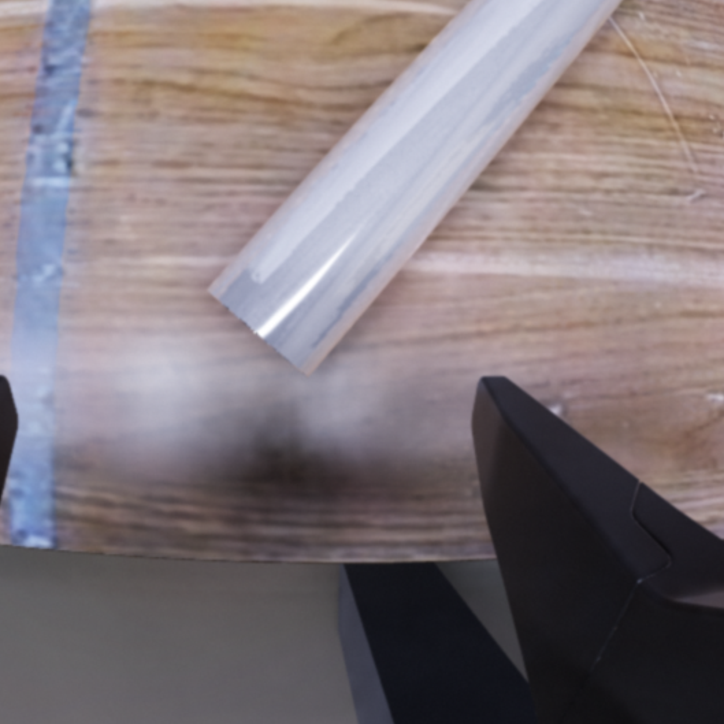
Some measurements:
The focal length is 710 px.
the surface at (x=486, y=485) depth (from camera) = 10.5cm
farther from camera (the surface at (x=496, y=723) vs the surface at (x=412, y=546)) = the surface at (x=496, y=723)
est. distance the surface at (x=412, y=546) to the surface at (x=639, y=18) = 24.4cm
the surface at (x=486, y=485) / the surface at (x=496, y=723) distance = 53.6cm
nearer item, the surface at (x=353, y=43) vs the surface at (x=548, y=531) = the surface at (x=548, y=531)
